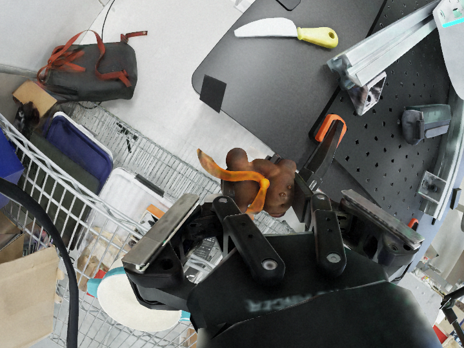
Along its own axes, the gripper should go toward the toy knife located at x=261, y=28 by 0.014 metres right and 0.142 metres up.
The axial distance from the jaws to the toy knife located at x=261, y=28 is 0.098 metres.
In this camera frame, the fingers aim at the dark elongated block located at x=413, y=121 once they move up.
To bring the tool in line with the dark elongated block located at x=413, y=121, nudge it right.
